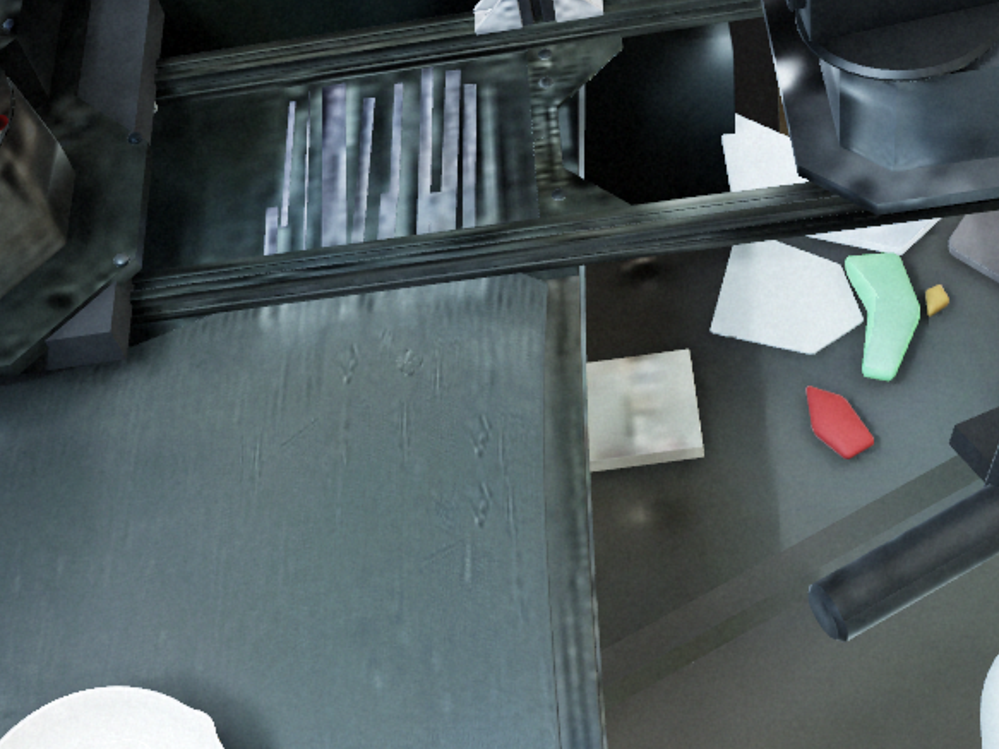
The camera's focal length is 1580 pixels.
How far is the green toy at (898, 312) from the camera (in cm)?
96.6
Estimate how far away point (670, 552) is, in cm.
90.5
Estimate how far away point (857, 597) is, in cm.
55.2
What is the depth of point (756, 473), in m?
0.927
